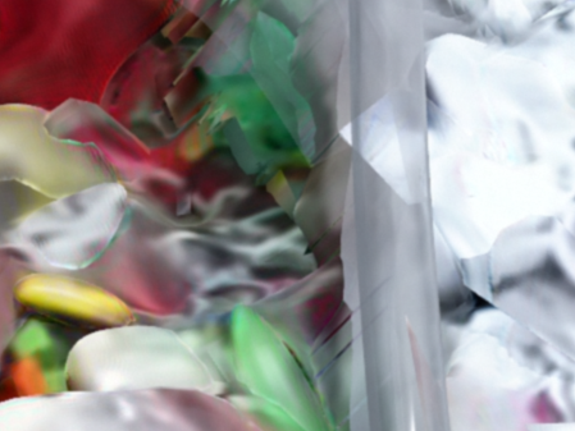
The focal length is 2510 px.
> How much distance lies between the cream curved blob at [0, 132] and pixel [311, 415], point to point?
141 mm
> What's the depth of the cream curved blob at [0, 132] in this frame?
796 mm
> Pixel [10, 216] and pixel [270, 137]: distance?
133 mm
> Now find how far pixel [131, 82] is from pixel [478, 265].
239 mm
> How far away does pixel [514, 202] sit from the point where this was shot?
741 mm
